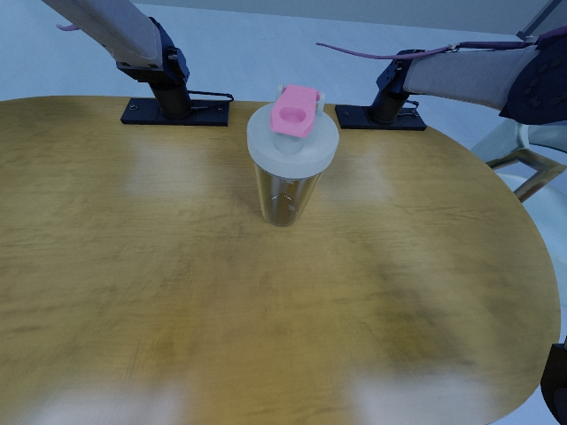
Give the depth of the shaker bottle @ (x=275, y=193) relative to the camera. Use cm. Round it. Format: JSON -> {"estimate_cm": 22}
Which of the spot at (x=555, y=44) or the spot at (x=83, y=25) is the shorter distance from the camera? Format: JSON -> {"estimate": "spot at (x=555, y=44)"}
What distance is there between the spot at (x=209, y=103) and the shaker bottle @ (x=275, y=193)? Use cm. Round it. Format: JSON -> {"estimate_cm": 35}
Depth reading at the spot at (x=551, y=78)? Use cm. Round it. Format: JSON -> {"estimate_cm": 16}
